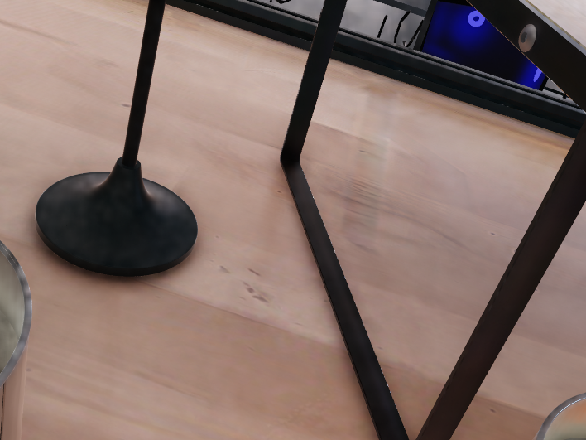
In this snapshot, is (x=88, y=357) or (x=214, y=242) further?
(x=214, y=242)

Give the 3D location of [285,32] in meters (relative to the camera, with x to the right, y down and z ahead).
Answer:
(-0.006, -0.139, 0.543)

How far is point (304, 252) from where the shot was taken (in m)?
0.34

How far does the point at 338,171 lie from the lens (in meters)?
0.41

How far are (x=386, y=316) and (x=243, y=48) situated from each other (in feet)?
0.88

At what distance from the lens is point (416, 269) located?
1.139 feet

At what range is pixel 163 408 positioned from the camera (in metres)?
0.24

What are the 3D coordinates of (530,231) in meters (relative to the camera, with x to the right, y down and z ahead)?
(0.059, 0.003, 0.183)

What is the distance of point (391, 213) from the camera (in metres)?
0.38

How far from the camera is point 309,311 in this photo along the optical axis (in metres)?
0.30

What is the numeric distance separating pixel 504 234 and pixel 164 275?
0.19 m

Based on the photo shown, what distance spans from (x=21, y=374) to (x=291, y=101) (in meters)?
0.35

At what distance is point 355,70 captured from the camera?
1.759 ft

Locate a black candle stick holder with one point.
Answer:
(146,232)

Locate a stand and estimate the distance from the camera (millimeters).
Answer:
(576, 35), 181 millimeters

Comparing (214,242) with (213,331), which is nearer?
(213,331)

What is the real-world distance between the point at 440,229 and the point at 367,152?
7.4 cm

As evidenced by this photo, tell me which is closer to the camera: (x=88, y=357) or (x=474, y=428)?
(x=88, y=357)

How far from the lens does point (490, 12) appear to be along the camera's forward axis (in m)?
0.21
